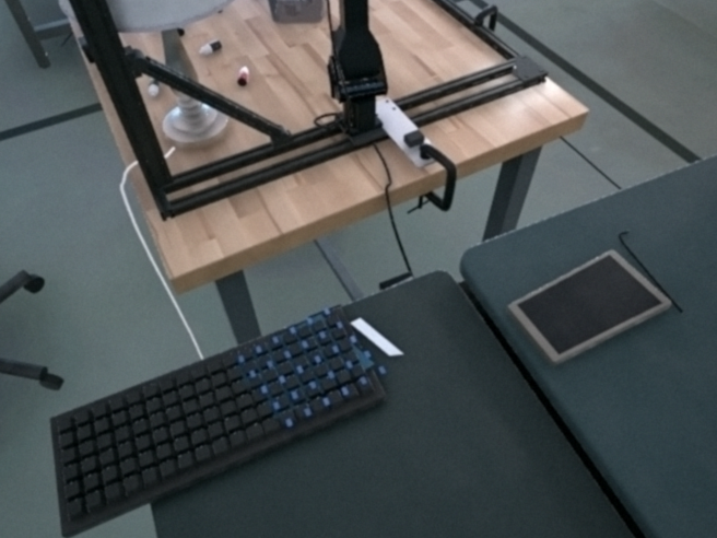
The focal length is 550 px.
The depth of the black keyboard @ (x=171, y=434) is 0.613 m.
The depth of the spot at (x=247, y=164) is 0.930 m.
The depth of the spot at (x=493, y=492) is 0.588 m.
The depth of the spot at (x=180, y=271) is 0.802 m.
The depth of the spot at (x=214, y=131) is 0.960 m.
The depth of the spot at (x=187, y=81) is 0.769 m.
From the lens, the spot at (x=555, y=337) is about 0.638 m away.
